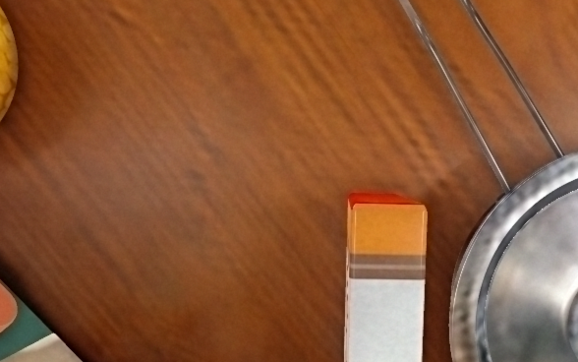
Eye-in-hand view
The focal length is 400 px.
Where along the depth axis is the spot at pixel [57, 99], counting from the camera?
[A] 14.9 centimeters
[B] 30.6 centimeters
A
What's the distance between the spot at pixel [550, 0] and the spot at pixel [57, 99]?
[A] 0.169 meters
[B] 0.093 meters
A
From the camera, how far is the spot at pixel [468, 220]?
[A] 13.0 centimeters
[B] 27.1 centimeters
A
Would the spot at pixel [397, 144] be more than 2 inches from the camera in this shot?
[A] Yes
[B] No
A
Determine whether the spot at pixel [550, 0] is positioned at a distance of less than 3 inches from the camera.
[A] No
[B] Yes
A
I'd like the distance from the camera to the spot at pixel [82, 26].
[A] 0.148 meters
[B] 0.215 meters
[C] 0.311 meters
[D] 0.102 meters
A
